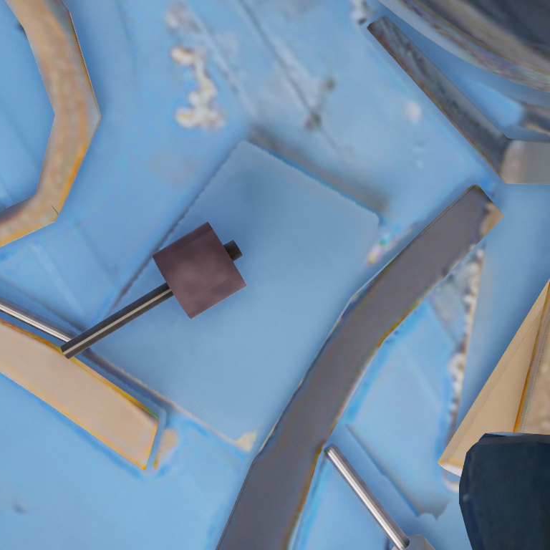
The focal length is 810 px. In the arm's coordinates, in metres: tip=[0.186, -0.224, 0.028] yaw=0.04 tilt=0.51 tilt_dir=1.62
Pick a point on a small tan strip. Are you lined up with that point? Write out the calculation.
Small tan strip: pixel (20, 349)
Spot straight below the gripper: (182, 349)
Gap right in the picture ≈ -0.034 m
Gap up in the picture ≈ 0.000 m
Picture right, in the arm's axes = (cos(yaw), sin(yaw)) = (cos(0.04), sin(0.04)) = (0.999, 0.040)
Picture up, in the arm's axes = (-sin(yaw), cos(yaw)) = (-0.040, 0.999)
Move = gap right * picture right + gap up * picture up = -0.034 * (0.999, 0.040) + 0.000 * (-0.040, 0.999) = (-0.034, -0.001) m
Goal = tip + move = (0.186, -0.224) + (-0.034, -0.001) = (0.152, -0.225) m
Length of the move = sqrt((-0.034)^2 + (-0.001)^2) = 0.034 m
Lined up (within 0.02 m)? 0.034 >= 0.02, so no
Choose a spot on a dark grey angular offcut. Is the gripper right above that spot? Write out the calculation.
Dark grey angular offcut: pixel (488, 141)
Spot straight below the gripper: (182, 349)
Gap right in the picture ≈ 0.063 m
Gap up in the picture ≈ 0.044 m
Picture right, in the arm's axes = (cos(yaw), sin(yaw)) = (cos(0.04), sin(0.04)) = (0.999, 0.040)
Picture up, in the arm's axes = (-sin(yaw), cos(yaw)) = (-0.040, 0.999)
Move = gap right * picture right + gap up * picture up = 0.063 * (0.999, 0.040) + 0.044 * (-0.040, 0.999) = (0.061, 0.046) m
Goal = tip + move = (0.186, -0.224) + (0.061, 0.046) = (0.247, -0.178) m
Length of the move = sqrt(0.061^2 + 0.046^2) = 0.076 m
Lined up (within 0.02 m)? 0.076 >= 0.02, so no
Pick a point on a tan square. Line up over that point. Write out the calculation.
Tan square: pixel (501, 404)
Spot straight below the gripper: (182, 349)
Gap right in the picture ≈ 0.065 m
Gap up in the picture ≈ -0.011 m
Picture right, in the arm's axes = (cos(yaw), sin(yaw)) = (cos(0.04), sin(0.04)) = (0.999, 0.040)
Picture up, in the arm's axes = (-sin(yaw), cos(yaw)) = (-0.040, 0.999)
Move = gap right * picture right + gap up * picture up = 0.065 * (0.999, 0.040) + (-0.011) * (-0.040, 0.999) = (0.065, -0.008) m
Goal = tip + move = (0.186, -0.224) + (0.065, -0.008) = (0.251, -0.232) m
Length of the move = sqrt(0.065^2 + (-0.008)^2) = 0.065 m
Already lined up (within 0.02 m)? 0.065 >= 0.02, so no
